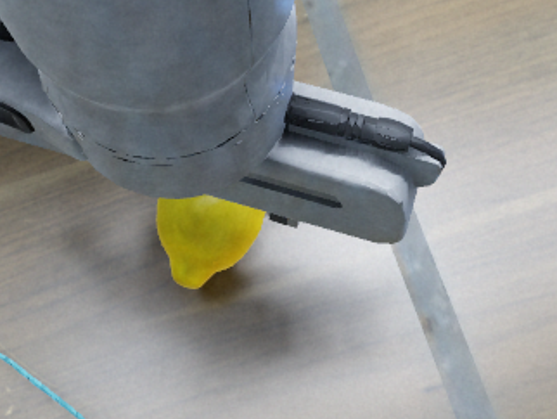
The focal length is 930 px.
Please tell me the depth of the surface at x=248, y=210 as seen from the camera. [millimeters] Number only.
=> 499
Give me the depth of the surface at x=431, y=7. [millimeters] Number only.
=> 586
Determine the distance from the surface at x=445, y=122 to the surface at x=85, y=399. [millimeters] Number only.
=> 265
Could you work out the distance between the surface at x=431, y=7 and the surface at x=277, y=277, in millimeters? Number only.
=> 194
